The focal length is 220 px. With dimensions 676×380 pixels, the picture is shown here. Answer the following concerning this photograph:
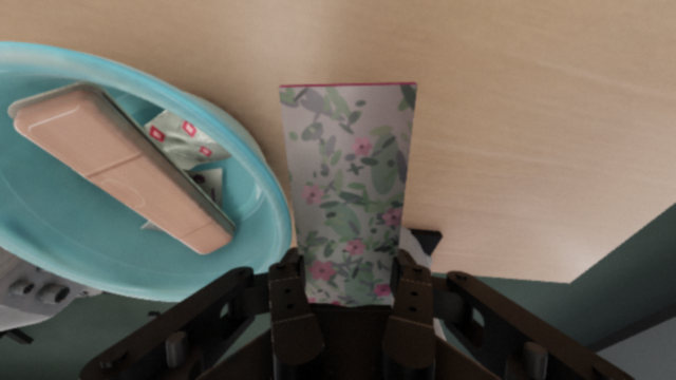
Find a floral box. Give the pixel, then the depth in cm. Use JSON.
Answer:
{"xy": [326, 121], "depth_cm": 9.4}

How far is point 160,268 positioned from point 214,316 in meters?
0.235

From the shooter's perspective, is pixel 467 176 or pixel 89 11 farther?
pixel 467 176

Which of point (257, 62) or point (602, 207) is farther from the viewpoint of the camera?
point (602, 207)

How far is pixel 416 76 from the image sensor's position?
204 mm

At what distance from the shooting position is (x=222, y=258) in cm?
26.3

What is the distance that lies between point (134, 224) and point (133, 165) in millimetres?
141

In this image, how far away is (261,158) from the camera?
156 millimetres

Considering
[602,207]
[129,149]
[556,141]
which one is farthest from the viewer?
[602,207]

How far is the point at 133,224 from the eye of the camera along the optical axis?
255mm

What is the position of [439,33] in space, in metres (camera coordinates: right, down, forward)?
(0.087, -0.133, 0.185)

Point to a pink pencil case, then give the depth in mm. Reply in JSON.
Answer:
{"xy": [75, 128], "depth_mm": 135}

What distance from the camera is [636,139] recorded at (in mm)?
253

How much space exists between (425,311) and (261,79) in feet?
0.706

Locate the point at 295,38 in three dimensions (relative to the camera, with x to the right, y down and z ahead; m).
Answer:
(-0.036, -0.127, 0.183)

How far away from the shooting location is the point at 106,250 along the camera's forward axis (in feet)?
0.756

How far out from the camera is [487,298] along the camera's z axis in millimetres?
84

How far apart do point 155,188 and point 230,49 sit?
5.22 inches

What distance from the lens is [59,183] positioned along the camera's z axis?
204 millimetres
